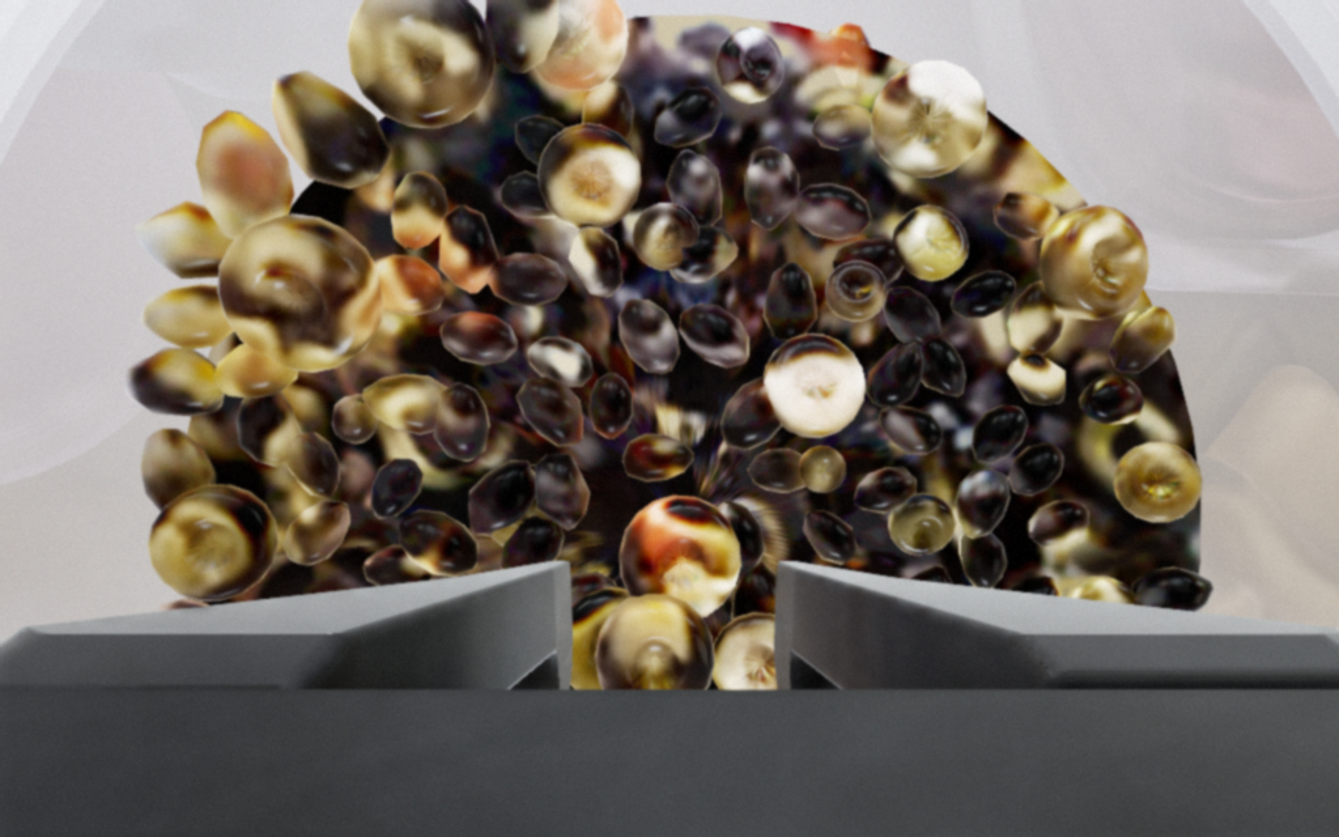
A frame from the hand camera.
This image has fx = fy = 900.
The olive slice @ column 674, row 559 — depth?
roughly 5.1 inches
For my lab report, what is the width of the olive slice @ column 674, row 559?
roughly 0.7 inches
